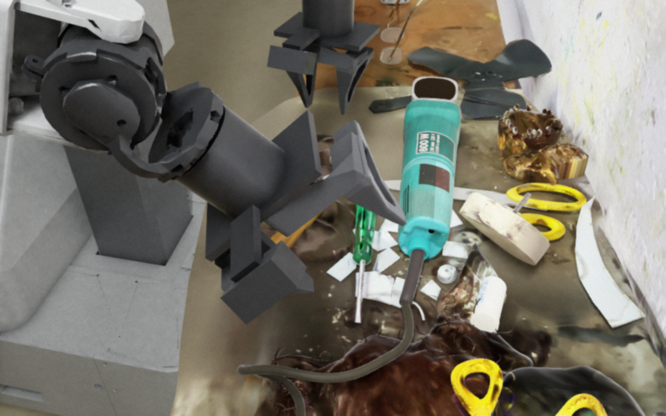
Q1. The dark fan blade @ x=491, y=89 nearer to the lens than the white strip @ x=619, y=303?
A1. no

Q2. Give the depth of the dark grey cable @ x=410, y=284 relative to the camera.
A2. 76.1 centimeters

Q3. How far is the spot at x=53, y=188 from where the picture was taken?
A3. 107.4 centimeters

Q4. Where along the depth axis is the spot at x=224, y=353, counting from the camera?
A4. 74.0 centimeters

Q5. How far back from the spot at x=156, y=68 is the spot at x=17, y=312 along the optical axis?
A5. 62.4 centimeters

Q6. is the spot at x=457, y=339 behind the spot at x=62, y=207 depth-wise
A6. no

